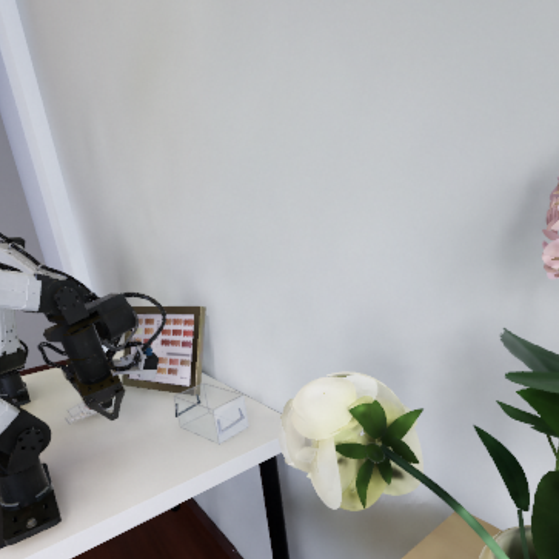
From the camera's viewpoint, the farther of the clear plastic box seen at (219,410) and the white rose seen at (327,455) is the clear plastic box.
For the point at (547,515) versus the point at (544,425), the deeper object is the point at (544,425).
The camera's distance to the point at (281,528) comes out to 0.727 metres.
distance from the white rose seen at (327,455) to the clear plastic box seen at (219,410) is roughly 0.520 metres
